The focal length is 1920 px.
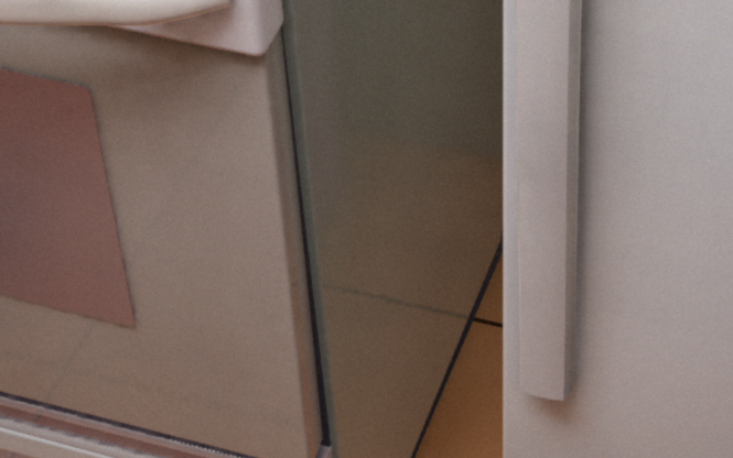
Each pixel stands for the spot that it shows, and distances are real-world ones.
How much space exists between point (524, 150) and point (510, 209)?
0.287ft

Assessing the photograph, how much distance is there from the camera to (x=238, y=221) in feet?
4.984

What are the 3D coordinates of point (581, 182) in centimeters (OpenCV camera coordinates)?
(13.3, -2.9, 118.1)

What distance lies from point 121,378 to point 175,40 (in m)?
0.436

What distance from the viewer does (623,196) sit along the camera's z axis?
117.7 centimetres

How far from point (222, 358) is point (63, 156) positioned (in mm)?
238

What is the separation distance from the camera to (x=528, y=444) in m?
1.385

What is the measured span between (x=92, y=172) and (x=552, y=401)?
0.433 meters

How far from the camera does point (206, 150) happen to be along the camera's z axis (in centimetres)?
147.2

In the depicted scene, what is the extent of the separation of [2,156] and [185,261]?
0.170 m

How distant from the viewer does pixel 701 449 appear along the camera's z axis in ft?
4.331

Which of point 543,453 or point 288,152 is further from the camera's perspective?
point 288,152

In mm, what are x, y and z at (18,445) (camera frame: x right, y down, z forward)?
(-339, 211, 1881)

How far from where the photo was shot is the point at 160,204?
153.7 cm

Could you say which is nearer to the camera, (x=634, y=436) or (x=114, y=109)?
(x=634, y=436)

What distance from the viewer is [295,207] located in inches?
60.11

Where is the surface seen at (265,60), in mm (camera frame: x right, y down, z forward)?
(-73, -122, 1383)

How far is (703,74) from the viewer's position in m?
1.086

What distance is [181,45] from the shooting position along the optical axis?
140.1 centimetres

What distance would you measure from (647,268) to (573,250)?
0.049 meters

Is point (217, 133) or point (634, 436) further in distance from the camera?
point (217, 133)
